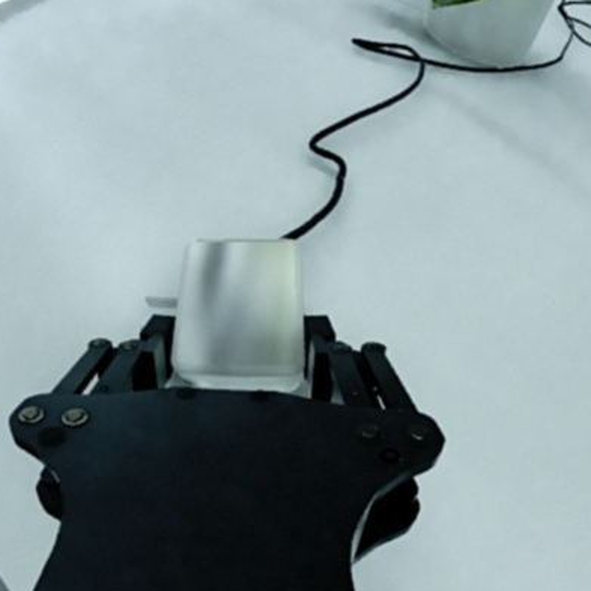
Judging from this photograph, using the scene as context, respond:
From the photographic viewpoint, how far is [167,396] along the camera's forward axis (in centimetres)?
8.3

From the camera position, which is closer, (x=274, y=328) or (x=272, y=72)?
(x=274, y=328)

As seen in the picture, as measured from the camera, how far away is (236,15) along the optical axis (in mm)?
316

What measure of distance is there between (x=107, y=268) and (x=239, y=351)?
0.10 m

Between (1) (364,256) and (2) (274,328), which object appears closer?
(2) (274,328)

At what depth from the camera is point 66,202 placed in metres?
0.20

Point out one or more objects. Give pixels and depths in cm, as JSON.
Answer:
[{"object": "green potted plant", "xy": [501, 0], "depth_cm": 23.3}, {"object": "black cable", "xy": [385, 104], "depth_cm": 22.7}, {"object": "small white charger", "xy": [263, 333], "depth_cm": 13.3}]

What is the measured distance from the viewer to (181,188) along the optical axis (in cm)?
20.7

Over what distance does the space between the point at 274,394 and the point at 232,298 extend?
0.06m

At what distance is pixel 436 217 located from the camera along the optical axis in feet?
0.68

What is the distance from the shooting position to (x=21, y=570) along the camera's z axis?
11.1 centimetres

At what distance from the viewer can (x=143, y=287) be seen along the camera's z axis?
0.583 feet

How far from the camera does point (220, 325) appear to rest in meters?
0.13

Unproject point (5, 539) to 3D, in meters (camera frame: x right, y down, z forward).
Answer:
(-0.120, 0.113, 0.116)

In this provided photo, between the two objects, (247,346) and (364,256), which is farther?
(364,256)

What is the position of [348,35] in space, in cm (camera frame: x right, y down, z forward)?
(5.3, -23.5, 30.4)

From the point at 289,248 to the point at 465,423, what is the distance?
0.11 meters

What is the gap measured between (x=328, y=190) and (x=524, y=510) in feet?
0.63
